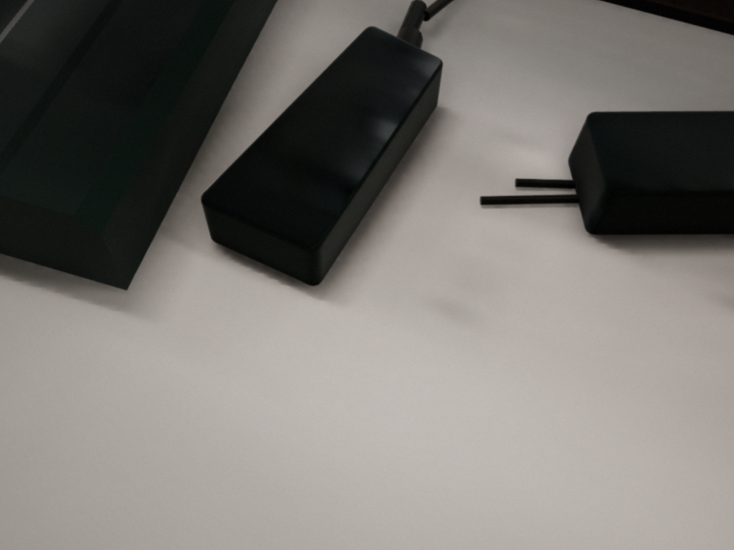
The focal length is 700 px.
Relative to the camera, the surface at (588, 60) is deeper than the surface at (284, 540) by 13 cm.
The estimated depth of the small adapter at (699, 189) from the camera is 27 cm.
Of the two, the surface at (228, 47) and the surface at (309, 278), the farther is the surface at (228, 47).
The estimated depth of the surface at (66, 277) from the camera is 28 cm.
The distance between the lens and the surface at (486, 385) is 25 cm.
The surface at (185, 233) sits 29 cm from the camera.
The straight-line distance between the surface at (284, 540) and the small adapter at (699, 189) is 20 cm.
